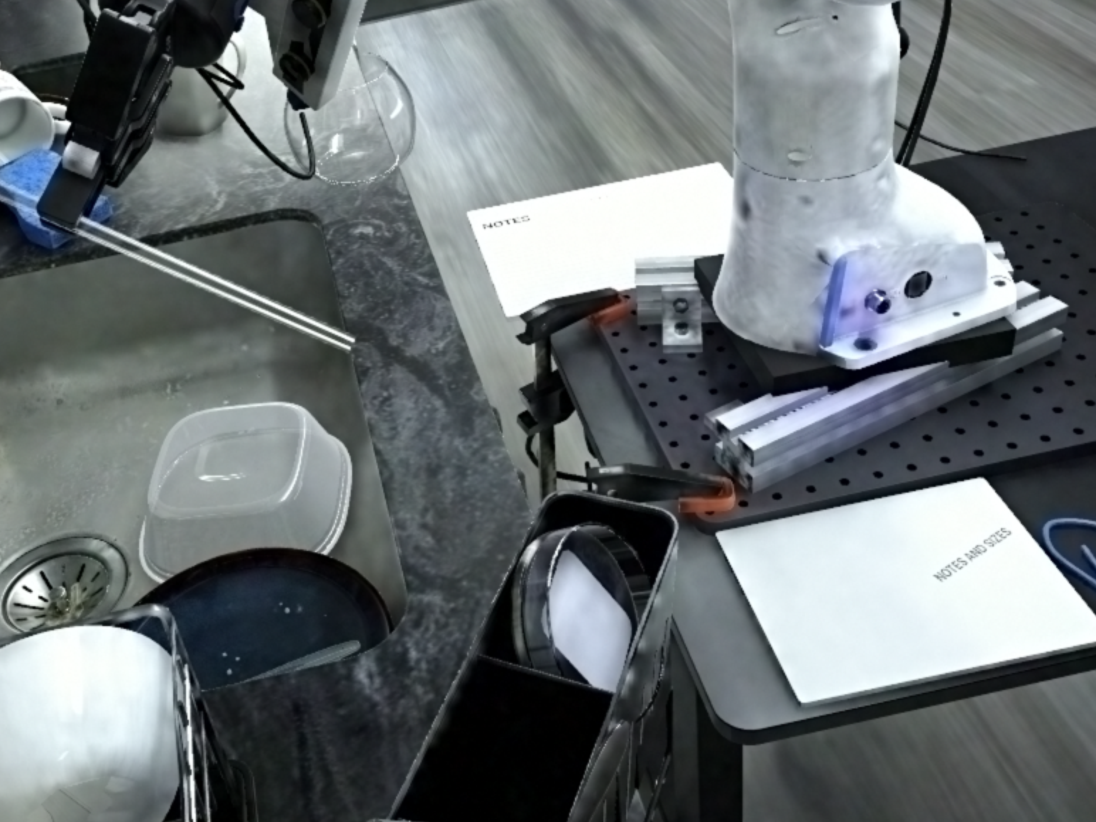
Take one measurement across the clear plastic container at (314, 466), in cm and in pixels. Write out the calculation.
Real size ~ 17.4 cm
Edges: (146, 502), (351, 467)
Size in pixels = sqrt((351 - 146)**2 + (502 - 467)**2) = 208 px
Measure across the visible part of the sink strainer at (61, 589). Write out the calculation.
Real size ~ 8.3 cm
Edges: (5, 603), (109, 579)
Size in pixels = sqrt((109 - 5)**2 + (603 - 579)**2) = 107 px
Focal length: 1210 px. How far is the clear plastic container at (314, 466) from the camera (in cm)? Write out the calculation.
Distance = focal length * real size / size in pixels = 1210 * 17.4 / 208 = 101.2 cm
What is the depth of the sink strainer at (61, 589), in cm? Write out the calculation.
Distance = focal length * real size / size in pixels = 1210 * 8.3 / 107 = 93.9 cm
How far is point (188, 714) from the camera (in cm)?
50.4
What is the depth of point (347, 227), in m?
1.076
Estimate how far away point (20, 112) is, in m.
1.316
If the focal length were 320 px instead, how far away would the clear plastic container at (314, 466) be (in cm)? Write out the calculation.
Distance = focal length * real size / size in pixels = 320 * 17.4 / 208 = 26.8 cm
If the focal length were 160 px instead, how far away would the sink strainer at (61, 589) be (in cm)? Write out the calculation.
Distance = focal length * real size / size in pixels = 160 * 8.3 / 107 = 12.4 cm
